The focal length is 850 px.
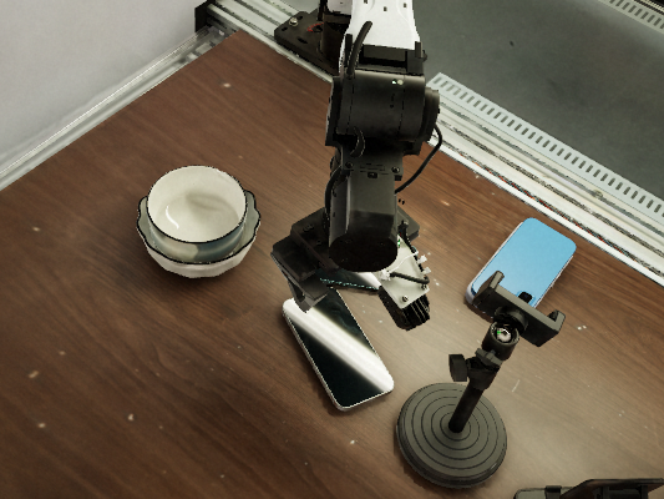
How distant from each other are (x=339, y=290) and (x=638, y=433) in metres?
0.357

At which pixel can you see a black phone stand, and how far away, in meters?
[444, 422], 0.869 meters

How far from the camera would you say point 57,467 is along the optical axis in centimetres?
81.6

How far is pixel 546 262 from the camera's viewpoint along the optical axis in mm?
1016

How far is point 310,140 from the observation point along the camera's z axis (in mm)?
1123

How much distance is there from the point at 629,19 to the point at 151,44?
0.751 metres

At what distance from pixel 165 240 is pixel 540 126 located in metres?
0.562

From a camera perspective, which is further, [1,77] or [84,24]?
[84,24]

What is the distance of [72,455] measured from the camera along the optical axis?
0.824 meters

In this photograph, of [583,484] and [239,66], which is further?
[239,66]

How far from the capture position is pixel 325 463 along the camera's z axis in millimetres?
851

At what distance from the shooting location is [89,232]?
988 millimetres

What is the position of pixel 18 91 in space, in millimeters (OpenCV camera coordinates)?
(-387, -194, 1043)

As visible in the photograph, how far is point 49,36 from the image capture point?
1034 millimetres

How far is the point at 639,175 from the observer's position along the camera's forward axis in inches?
45.40

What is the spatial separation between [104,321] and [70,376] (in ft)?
0.238

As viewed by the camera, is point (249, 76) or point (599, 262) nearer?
point (599, 262)

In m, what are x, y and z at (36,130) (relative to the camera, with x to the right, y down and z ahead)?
(-0.388, -0.156, 1.111)
